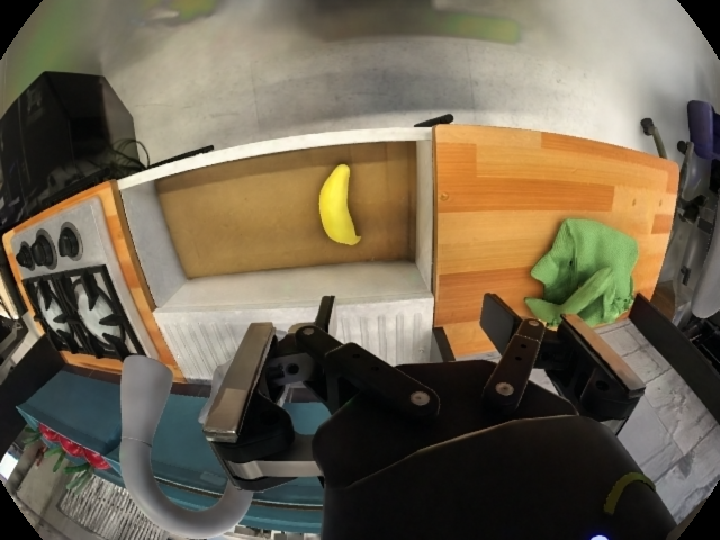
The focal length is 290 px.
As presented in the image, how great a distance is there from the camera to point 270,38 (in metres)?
0.58

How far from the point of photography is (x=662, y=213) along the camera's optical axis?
23.3cm

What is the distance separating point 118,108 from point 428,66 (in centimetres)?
95.1

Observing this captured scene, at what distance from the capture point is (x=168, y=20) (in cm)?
50.8

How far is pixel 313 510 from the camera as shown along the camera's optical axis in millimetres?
214

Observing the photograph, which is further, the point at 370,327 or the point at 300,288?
the point at 300,288

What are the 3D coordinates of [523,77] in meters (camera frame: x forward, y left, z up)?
(0.630, -0.494, 0.582)

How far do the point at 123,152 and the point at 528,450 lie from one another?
1021 millimetres

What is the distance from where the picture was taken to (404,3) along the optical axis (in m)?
0.55

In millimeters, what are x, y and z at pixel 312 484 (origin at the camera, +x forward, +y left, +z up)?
(178, 37, -167)

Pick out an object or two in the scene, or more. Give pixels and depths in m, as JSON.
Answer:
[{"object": "stove knob", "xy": [68, 240], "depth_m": 0.208}, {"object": "gray faucet", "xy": [144, 399], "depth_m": 0.124}, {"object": "yellow banana", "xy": [342, 224], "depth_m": 0.311}, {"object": "green towel", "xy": [574, 266], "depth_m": 0.237}, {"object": "red toy vegetables", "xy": [95, 458], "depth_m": 0.179}]

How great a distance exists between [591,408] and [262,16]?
3.166 feet

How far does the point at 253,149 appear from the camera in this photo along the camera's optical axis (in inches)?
8.77

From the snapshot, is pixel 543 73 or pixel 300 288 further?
pixel 543 73

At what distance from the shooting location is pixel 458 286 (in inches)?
10.62

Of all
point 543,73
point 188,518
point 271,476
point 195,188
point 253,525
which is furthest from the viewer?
point 543,73

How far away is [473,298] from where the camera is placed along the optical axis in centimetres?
27.6

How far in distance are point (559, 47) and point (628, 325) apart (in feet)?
2.90
